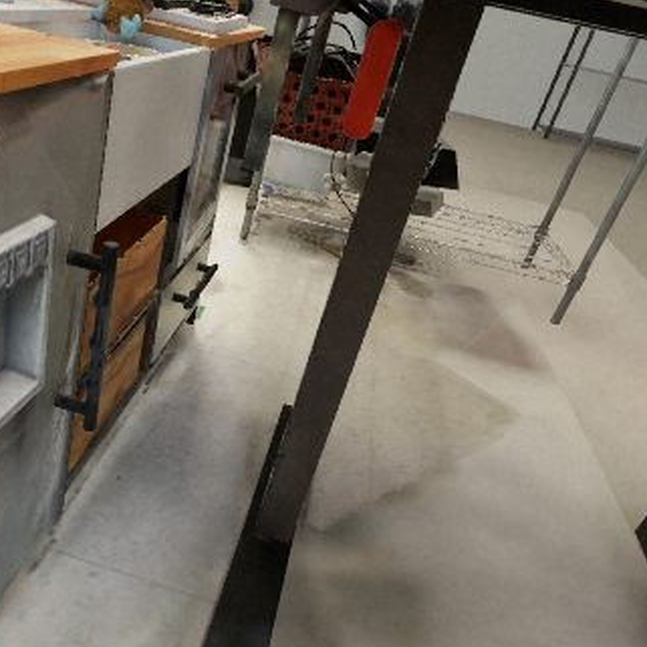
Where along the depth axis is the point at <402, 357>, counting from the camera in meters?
Estimated at 1.544 metres.

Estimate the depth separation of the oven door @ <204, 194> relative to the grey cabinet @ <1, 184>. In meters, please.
I'd say 0.711 metres.

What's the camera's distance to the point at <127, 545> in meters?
Looks like 0.815 metres.

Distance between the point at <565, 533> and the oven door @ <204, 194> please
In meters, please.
Estimated: 0.812 metres.

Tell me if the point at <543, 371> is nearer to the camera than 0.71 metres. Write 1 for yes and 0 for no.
0

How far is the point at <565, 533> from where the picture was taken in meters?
It's roughly 1.126 metres from the lens.

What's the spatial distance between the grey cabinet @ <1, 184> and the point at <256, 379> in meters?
My estimate is 0.883 metres.

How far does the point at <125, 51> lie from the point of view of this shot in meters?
Maybe 0.860 metres.

